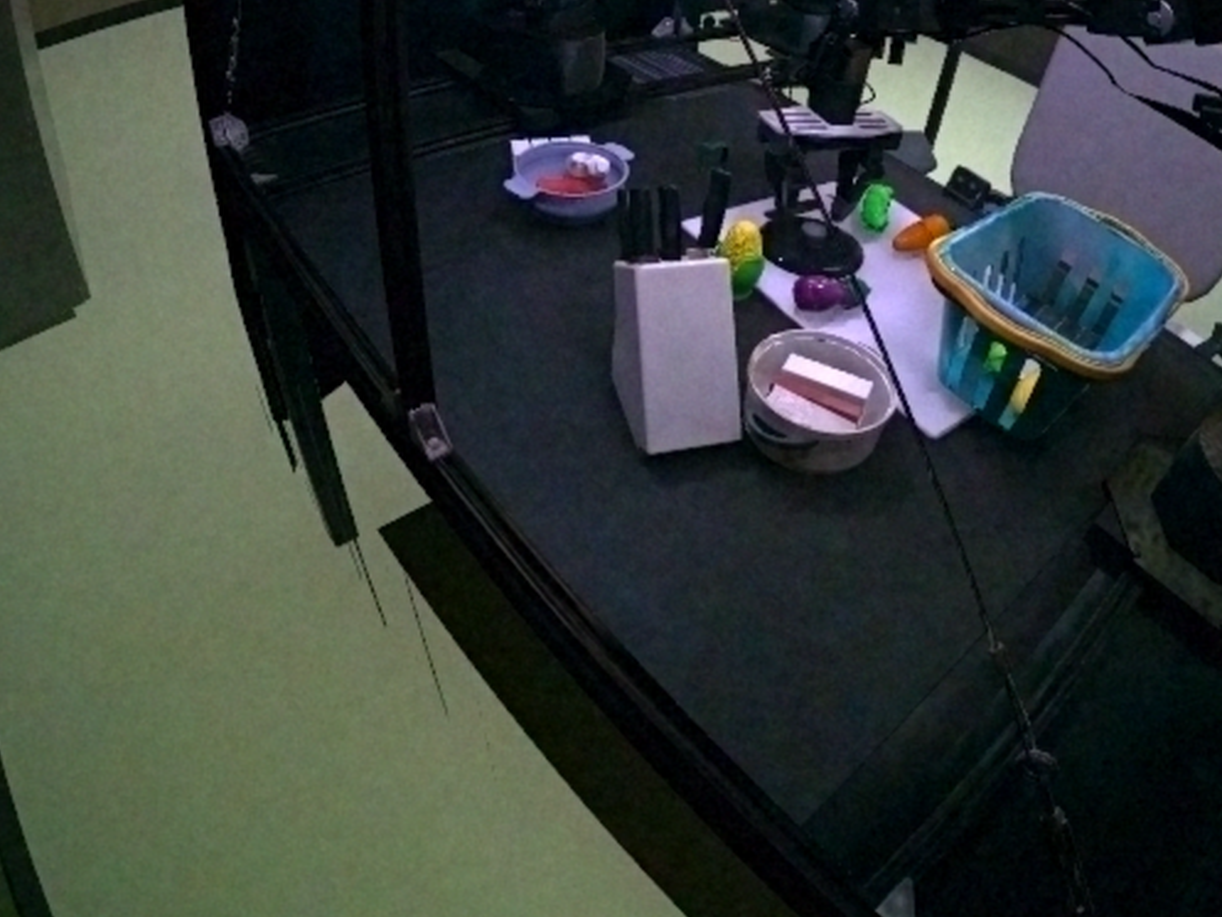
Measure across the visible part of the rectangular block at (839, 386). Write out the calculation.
Real size ≈ 7.5 cm
Opposite edges: (789, 355), (867, 404)
Size in pixels = √((867 - 789)² + (404 - 355)²) = 92 px
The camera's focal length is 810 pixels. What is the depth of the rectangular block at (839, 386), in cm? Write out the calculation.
Depth = focal length · real size / size in pixels = 810 · 7.5 / 92 = 66.0 cm
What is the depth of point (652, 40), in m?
1.264
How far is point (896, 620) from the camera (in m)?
0.524
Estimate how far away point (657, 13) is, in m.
1.292
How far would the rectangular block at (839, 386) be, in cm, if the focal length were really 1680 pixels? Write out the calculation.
Depth = focal length · real size / size in pixels = 1680 · 7.5 / 92 = 137.0 cm
